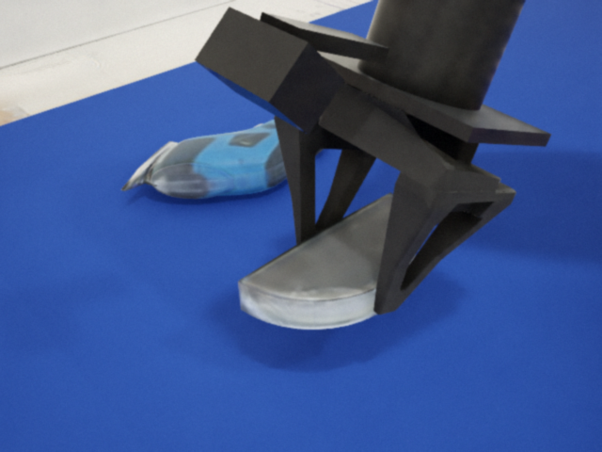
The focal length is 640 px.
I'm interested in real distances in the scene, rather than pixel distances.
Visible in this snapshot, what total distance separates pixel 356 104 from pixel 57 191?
0.296 meters

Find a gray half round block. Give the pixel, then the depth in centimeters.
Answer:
(271, 293), 29.3 centimeters

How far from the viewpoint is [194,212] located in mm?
455

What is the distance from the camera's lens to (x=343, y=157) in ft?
1.091

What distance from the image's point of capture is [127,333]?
0.360 m

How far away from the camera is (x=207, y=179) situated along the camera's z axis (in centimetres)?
44.7

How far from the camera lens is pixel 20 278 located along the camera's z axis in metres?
0.400

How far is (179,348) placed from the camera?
351 millimetres

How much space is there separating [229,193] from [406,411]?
0.694 feet

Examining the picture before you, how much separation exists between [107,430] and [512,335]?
22.0 centimetres

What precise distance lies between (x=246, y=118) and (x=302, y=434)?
1.092 ft

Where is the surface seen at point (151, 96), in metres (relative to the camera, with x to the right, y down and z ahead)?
(-0.142, -0.123, 0.608)

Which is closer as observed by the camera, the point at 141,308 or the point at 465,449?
the point at 465,449

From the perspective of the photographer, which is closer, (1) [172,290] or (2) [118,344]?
(2) [118,344]

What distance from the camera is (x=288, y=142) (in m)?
0.296

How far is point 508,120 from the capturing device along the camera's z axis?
0.893ft

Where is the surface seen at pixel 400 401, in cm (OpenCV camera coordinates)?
(5.0, 8.8, 32.1)

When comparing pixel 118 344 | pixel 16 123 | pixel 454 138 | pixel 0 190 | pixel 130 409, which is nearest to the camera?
pixel 454 138
